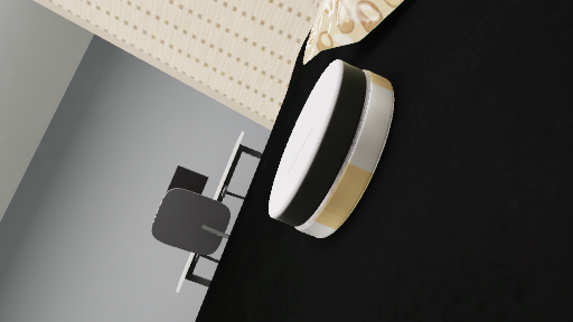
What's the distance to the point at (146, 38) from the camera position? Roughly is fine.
It's 41 in away.
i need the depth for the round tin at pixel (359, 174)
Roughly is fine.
Depth: 6 in.
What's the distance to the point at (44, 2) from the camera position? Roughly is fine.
Approximately 40 in.
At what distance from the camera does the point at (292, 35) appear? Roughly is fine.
I'd say 39 in.
